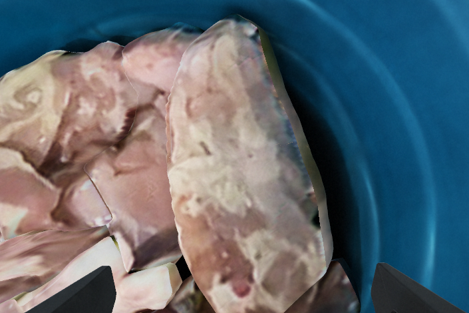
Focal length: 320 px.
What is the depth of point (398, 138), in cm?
20.4
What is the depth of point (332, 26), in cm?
21.4
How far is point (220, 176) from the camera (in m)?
0.21
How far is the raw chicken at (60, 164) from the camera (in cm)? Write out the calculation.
Physical size ≈ 12.4 cm
Endpoints: (33, 61), (78, 230)
Size in the image = √((78 - 33)² + (230 - 61)²) = 175 px
Depth = focal length · physical size / size in the image = 320 · 12.4 / 175 = 22.7 cm
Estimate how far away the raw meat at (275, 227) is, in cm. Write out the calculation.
Physical size ≈ 10.6 cm
Endpoints: (178, 241), (329, 220)
Size in the image = √((329 - 178)² + (241 - 220)²) = 152 px
Depth = focal length · physical size / size in the image = 320 · 10.6 / 152 = 22.3 cm
